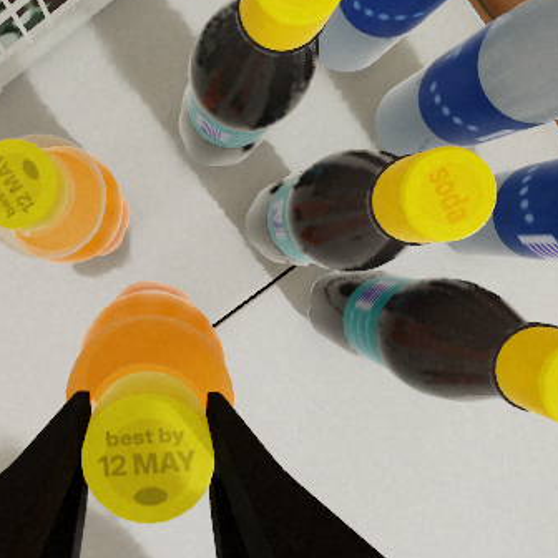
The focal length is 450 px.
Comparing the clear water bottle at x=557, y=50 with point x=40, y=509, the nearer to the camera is point x=40, y=509.
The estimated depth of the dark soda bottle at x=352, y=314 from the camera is 25.8 centimeters.
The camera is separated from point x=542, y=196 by 26.8 centimeters.
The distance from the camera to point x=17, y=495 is 5.7 centimeters.
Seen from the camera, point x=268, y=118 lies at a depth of 19.3 centimeters.
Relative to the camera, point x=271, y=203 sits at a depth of 25.0 centimeters.
